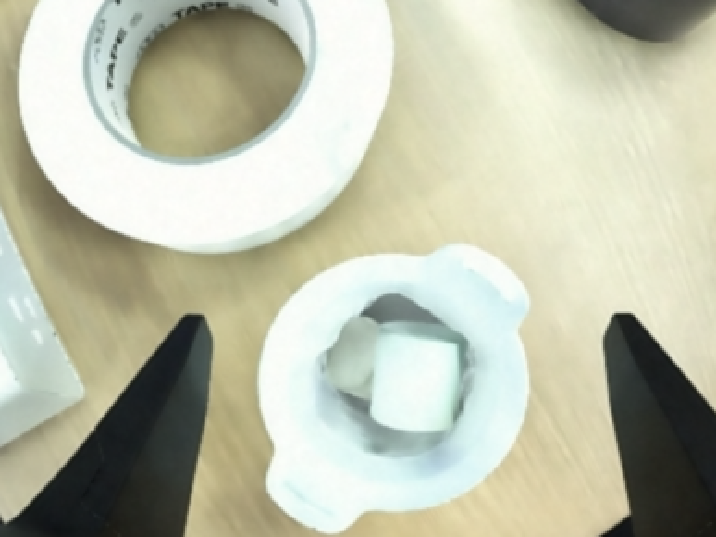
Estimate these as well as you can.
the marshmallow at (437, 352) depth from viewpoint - 17.7 cm
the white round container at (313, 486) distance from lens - 17.1 cm
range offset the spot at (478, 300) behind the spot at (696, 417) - 7.0 cm
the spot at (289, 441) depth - 17.3 cm
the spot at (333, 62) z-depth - 19.3 cm
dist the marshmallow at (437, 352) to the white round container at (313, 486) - 5.4 cm
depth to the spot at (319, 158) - 19.2 cm
